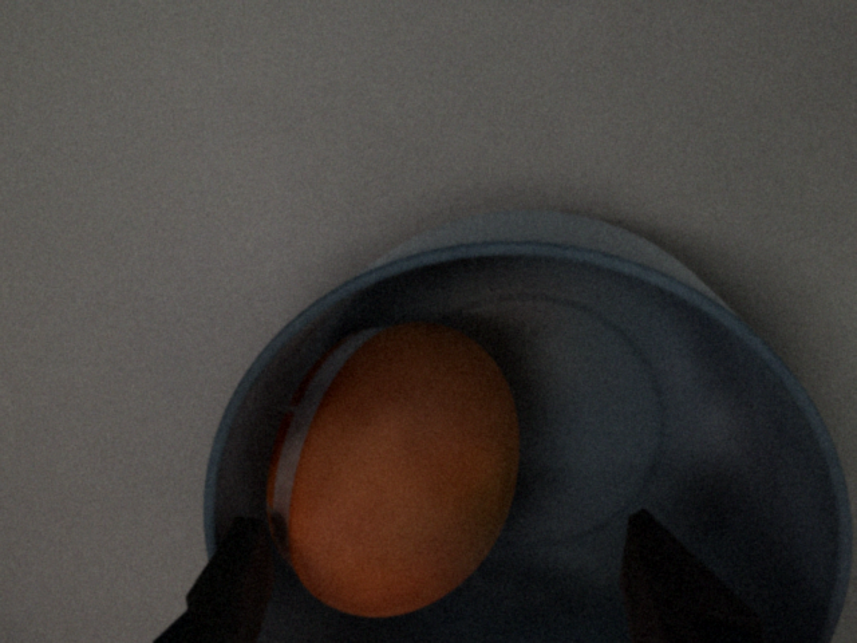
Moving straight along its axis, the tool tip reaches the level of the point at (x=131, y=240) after 0.06 m.
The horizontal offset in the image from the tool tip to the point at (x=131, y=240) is 0.07 m to the left.
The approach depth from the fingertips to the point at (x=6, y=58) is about 0.08 m.
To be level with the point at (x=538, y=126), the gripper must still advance 0.05 m.
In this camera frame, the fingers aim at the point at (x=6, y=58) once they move up.
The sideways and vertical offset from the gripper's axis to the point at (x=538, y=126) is 0.02 m to the right and 0.06 m up.
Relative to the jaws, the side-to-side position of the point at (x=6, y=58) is 0.10 m to the left.
